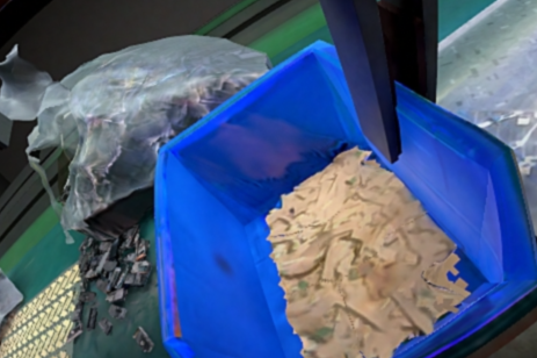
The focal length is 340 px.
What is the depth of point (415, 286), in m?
0.118
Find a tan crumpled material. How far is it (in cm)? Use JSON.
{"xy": [341, 234], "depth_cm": 14.9}
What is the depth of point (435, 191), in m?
0.119
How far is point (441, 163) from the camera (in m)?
0.098
